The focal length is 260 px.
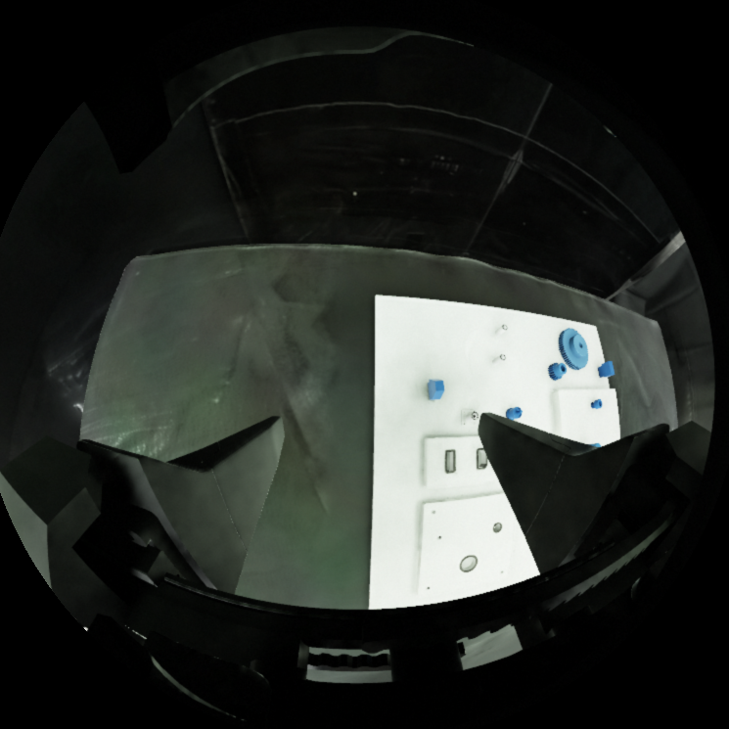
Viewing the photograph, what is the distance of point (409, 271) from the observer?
1.040 feet

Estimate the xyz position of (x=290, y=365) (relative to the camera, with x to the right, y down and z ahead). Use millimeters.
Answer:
(-79, 1, 272)

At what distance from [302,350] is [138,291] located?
0.295 m

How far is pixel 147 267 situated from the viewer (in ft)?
0.974

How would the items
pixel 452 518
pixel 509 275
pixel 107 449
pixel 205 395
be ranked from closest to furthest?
1. pixel 107 449
2. pixel 452 518
3. pixel 205 395
4. pixel 509 275

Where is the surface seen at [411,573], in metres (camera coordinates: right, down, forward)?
(0.050, 0.216, 0.209)

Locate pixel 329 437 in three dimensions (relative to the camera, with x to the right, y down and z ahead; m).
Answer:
(-0.035, 0.073, 0.253)

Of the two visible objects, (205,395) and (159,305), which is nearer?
(205,395)

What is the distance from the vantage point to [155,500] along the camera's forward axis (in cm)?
3.5

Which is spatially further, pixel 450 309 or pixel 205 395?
pixel 450 309

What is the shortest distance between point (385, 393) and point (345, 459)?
0.077 m

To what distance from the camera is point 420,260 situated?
0.322 meters

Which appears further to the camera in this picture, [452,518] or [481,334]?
[481,334]

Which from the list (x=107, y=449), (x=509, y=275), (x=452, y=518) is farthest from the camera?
(x=509, y=275)

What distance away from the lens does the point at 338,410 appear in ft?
0.861

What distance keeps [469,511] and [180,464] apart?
0.860ft

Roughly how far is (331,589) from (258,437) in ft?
0.797

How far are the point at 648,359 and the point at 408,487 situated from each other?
59.7 centimetres

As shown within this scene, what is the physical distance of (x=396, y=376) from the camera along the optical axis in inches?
10.69

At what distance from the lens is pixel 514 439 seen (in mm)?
82

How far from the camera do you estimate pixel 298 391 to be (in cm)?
26.5

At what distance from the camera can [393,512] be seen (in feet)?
0.753

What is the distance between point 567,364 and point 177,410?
505 mm
